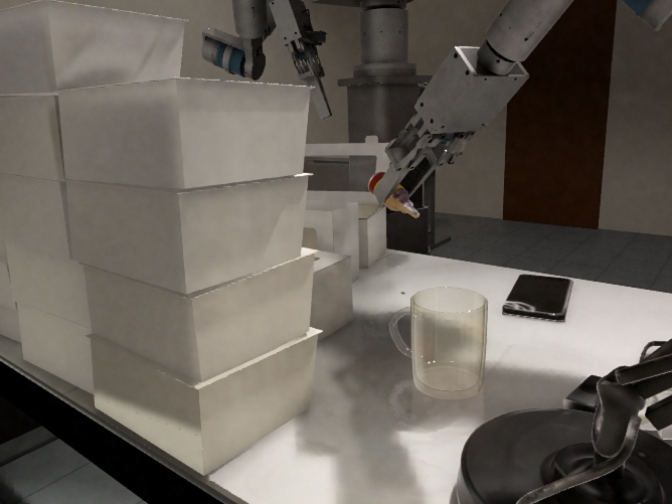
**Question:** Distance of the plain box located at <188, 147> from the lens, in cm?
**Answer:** Along the camera's viewing axis, the plain box located at <188, 147> is 34.6 cm out.

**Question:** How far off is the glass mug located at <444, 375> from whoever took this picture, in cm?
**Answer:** The image puts the glass mug located at <444, 375> at a depth of 47.7 cm.

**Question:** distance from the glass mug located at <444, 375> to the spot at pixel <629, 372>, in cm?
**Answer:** distance from the glass mug located at <444, 375> to the spot at pixel <629, 372> is roughly 21.0 cm

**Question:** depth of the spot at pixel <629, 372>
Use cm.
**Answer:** The spot at pixel <629, 372> is at a depth of 28.1 cm.

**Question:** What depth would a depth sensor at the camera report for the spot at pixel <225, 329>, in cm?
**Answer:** Seen from the camera, the spot at pixel <225, 329> lies at a depth of 39.9 cm.

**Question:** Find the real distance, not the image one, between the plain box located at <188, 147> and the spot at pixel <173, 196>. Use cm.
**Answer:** Between the plain box located at <188, 147> and the spot at pixel <173, 196>, the distance is 3.5 cm.

